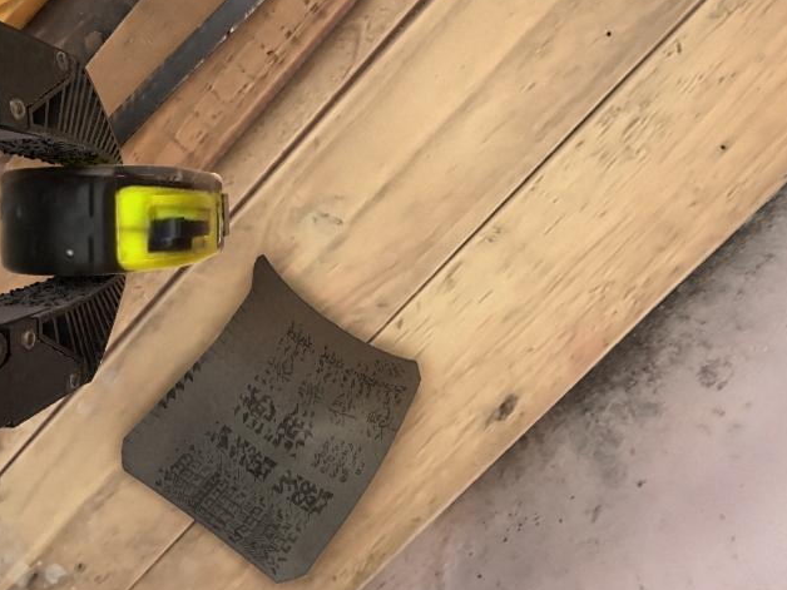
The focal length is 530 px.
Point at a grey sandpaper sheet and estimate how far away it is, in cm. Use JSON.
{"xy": [320, 412], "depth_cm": 28.6}
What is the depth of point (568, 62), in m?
0.268
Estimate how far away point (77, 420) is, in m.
0.304
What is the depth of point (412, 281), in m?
0.281
